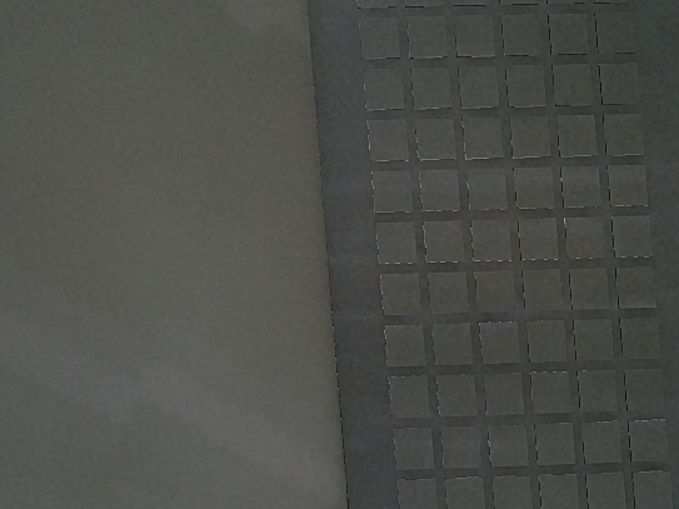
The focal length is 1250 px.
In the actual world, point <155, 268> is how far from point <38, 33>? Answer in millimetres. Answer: 79mm
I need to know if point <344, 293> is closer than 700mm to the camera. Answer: yes
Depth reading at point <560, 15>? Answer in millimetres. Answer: 474mm
